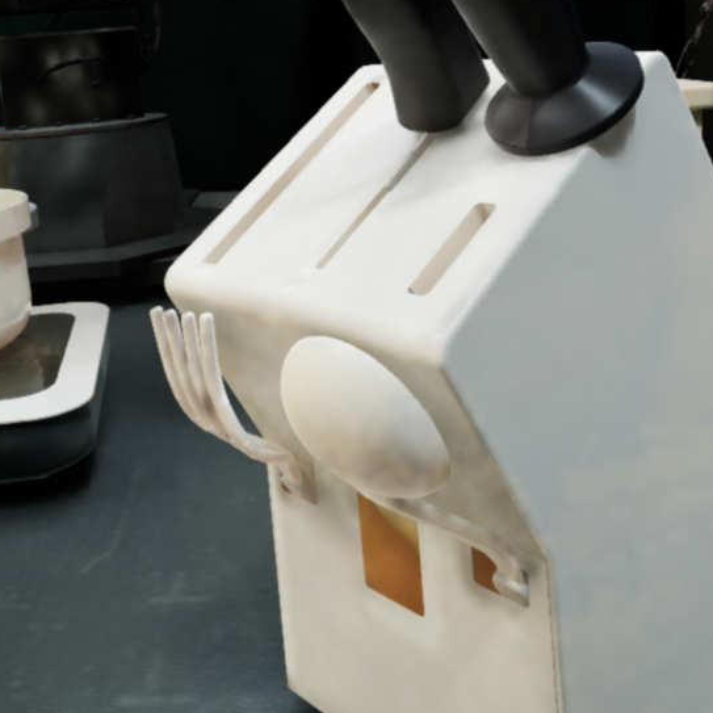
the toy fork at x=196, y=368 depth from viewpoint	178 millimetres.
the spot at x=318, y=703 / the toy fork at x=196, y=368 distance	84 millimetres.
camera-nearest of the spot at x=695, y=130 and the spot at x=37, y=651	The spot at x=695, y=130.
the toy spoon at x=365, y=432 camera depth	138 millimetres.
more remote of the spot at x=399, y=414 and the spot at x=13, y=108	The spot at x=13, y=108.
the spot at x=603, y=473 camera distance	163 millimetres.
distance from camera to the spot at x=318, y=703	221 millimetres.
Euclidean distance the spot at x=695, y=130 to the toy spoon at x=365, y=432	76 millimetres.
